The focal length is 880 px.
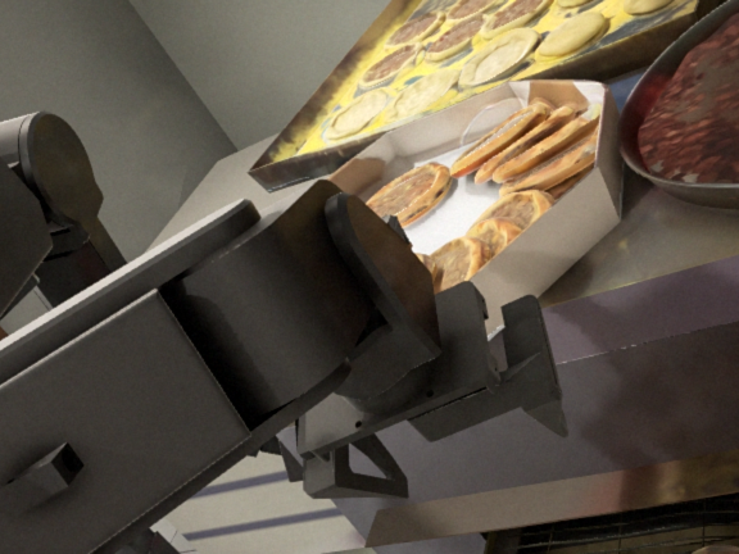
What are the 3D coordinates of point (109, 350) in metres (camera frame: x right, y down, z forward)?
(-0.085, 0.024, 0.291)

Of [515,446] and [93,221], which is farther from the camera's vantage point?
[93,221]

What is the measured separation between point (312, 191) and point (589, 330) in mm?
299

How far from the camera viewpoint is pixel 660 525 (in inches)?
28.81

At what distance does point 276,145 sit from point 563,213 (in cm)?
63.9

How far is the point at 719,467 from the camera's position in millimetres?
623

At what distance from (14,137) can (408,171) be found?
38.9cm

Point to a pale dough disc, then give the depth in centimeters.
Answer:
[593,23], 92.9 centimeters

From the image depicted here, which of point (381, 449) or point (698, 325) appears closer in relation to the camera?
point (381, 449)

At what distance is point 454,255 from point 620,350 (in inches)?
5.35

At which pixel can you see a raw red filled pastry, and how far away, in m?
(431, 23), 1.316 m

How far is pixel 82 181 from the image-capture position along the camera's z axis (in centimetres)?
94.4

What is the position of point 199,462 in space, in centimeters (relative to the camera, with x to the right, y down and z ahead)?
(-5.8, 6.3, 30.3)

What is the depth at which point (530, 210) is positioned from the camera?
64.4 cm

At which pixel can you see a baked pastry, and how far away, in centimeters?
[556,144], 69.3 centimeters

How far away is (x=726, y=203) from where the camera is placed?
0.56 meters

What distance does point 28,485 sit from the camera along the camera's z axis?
276 millimetres

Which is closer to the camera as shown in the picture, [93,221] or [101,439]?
[101,439]

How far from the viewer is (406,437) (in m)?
0.72

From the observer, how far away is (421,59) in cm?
120.7
